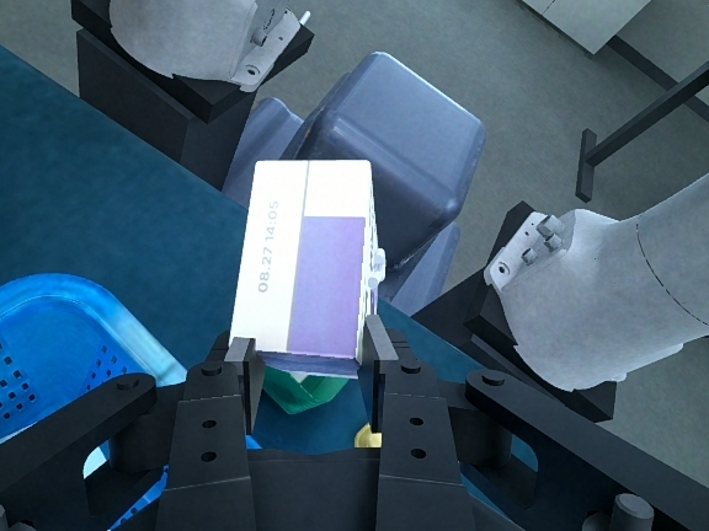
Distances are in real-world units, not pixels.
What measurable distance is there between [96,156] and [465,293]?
43.3 cm

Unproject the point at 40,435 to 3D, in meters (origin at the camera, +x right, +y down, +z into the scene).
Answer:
(-0.059, 0.032, 0.080)

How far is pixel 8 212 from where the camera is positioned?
31.7 centimetres

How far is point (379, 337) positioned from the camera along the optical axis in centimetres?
13.3

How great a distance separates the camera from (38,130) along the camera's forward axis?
0.357 m

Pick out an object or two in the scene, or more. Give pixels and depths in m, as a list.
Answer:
- white purple box [318, 327]: 0.129 m

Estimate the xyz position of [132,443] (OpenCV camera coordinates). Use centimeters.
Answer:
(-5.0, 4.0, 9.7)

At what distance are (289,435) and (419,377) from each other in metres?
0.260

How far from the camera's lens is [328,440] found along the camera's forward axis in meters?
0.350

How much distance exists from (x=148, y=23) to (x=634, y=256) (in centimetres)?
45.9

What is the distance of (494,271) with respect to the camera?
0.489 metres

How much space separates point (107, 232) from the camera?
0.344 meters

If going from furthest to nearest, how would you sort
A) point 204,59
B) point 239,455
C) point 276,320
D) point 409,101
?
point 409,101, point 204,59, point 276,320, point 239,455

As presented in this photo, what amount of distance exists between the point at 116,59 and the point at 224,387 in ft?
1.489

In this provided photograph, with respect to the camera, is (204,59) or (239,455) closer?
(239,455)

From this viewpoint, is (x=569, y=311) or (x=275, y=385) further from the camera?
(x=569, y=311)

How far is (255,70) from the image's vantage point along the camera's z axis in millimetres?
472

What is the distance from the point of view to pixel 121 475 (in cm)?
9.8
